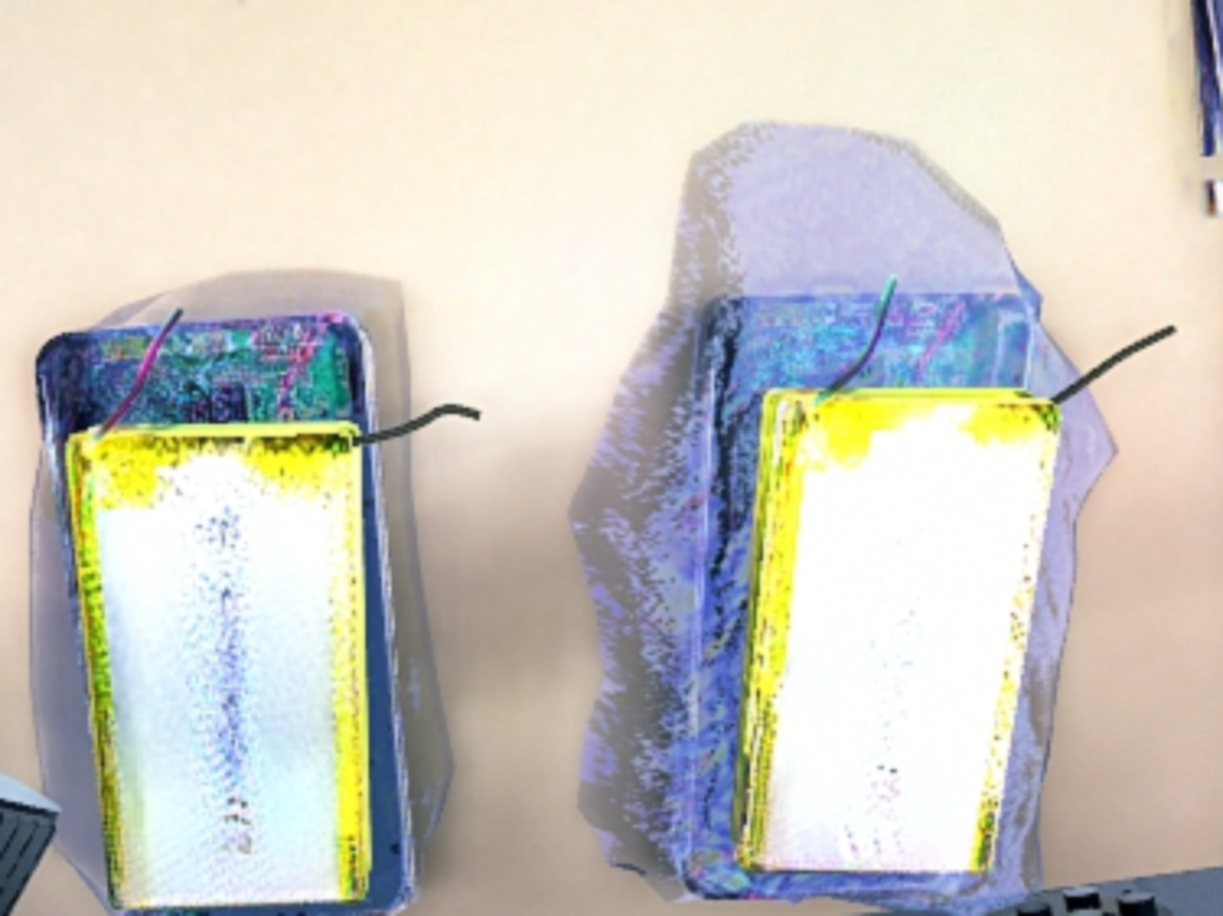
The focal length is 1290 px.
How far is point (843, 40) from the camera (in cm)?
29.1
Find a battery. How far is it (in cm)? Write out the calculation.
Location: (256, 695)
Endpoints: (158, 908), (275, 423)
Apparent size = sqrt((275 - 158)^2 + (908 - 423)^2) = 499 px
Physical size: about 11.6 cm
Depth = focal length * physical size / apparent size = 1290 * 11.6 / 499 = 30.0 cm
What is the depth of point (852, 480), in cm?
27.4
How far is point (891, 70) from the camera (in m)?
0.293
